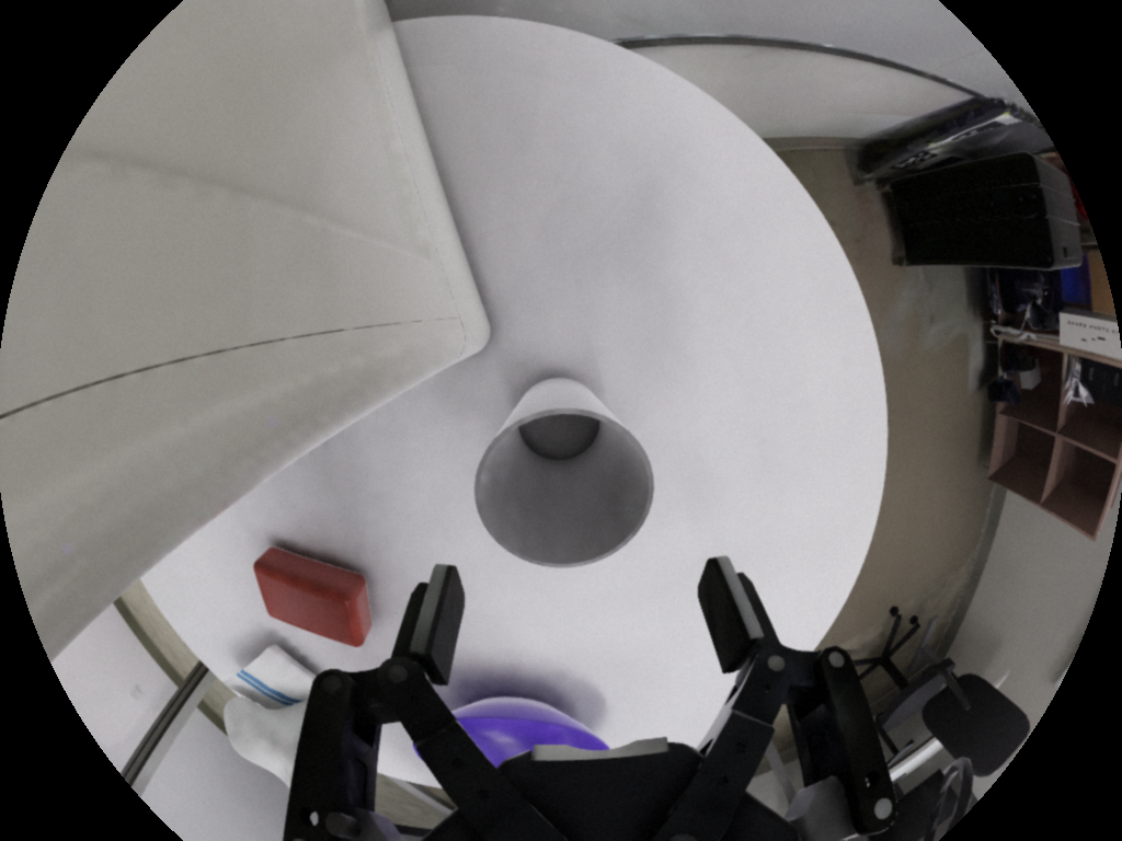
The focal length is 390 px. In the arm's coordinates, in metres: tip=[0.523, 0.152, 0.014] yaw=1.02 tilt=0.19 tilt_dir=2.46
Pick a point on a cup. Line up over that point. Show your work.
Cup: at (551, 490)
Where the gripper would land: (569, 449)
Offset right in the image ≈ -0.011 m
Offset up in the image ≈ -0.009 m
Image right, in the arm's axes = (cos(yaw), sin(yaw)) = (cos(1.02), sin(1.02)) = (0.523, 0.852)
Image up, in the arm's axes = (-sin(yaw), cos(yaw)) = (-0.852, 0.523)
Move = offset right · image right + offset up · image up = -0.011 · (0.523, 0.852) + (-0.009) · (-0.852, 0.523) = (0.002, -0.014) m
Goal = tip + move = (0.523, 0.152) + (0.002, -0.014) = (0.525, 0.138) m
Length of the move = √(0.002² + (-0.014)²) = 0.014 m
Lined up already (within 0.02 m)? 0.014 < 0.02, so yes
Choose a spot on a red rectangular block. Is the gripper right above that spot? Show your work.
Red rectangular block: at (297, 584)
Where the gripper would land: (569, 449)
Offset right in the image ≈ -0.207 m
Offset up in the image ≈ -0.102 m
Image right, in the arm's axes = (cos(yaw), sin(yaw)) = (cos(1.02), sin(1.02)) = (0.523, 0.852)
Image up, in the arm's axes = (-sin(yaw), cos(yaw)) = (-0.852, 0.523)
Move = offset right · image right + offset up · image up = -0.207 · (0.523, 0.852) + (-0.102) · (-0.852, 0.523) = (-0.021, -0.230) m
Goal = tip + move = (0.523, 0.152) + (-0.021, -0.230) = (0.502, -0.078) m
Length of the move = √((-0.021)² + (-0.230)²) = 0.231 m
Lined up (within 0.02 m)? 0.231 ≥ 0.02, so no
